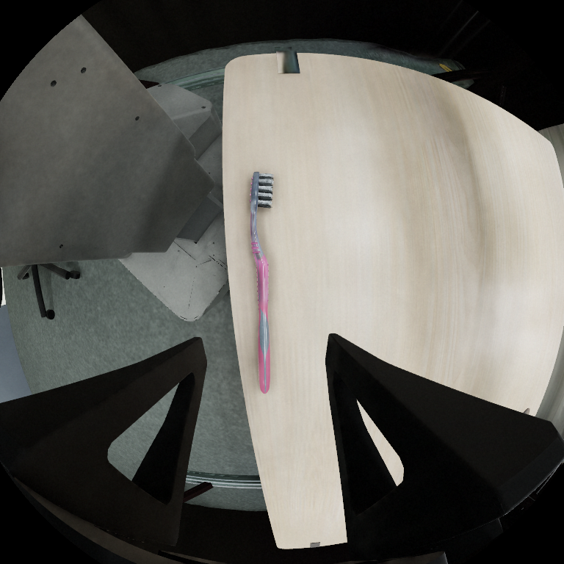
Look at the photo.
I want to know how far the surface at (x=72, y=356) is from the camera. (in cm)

85.5

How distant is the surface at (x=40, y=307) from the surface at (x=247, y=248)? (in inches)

53.4

